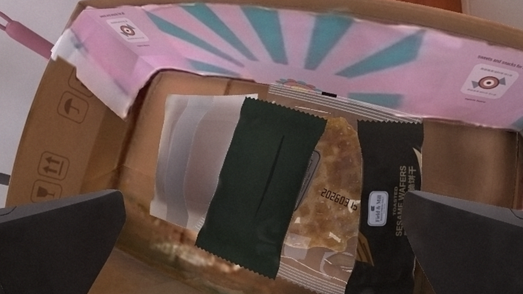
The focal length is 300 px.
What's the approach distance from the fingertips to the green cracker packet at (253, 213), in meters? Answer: Around 0.064 meters forward.
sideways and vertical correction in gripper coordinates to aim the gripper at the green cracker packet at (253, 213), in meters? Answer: Move the gripper 0.007 meters left and 0.031 meters down.
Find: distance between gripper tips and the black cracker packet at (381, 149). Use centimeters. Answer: 9.2 centimeters away.
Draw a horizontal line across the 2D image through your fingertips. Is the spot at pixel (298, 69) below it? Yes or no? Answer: No.
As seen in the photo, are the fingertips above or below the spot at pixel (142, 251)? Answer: In the photo, the fingertips are above the spot at pixel (142, 251).
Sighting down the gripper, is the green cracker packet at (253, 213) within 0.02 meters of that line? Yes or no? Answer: No.
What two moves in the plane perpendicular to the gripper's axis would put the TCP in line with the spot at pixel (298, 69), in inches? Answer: Aligning the claw with the spot at pixel (298, 69) in gripper coordinates takes 0.8 inches right and 1.8 inches up.
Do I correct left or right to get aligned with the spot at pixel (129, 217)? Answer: Left, as far as I can tell.
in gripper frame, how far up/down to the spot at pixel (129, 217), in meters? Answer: For the arm to point straight at the spot at pixel (129, 217), its up/down shift in gripper coordinates is 0.072 meters down.
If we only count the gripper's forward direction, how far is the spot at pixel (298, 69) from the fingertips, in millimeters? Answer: I'd say 103 millimeters.
